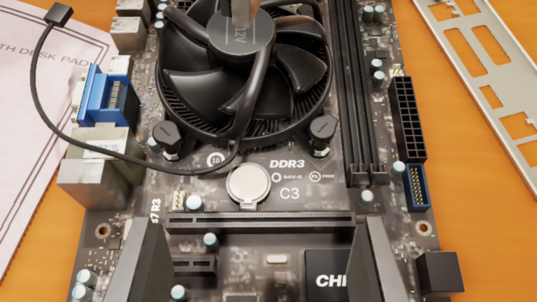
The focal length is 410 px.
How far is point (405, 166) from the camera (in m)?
0.205
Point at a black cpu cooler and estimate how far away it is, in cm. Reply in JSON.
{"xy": [194, 68], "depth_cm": 19.8}
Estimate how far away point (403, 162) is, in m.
0.209
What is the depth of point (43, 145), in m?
0.225
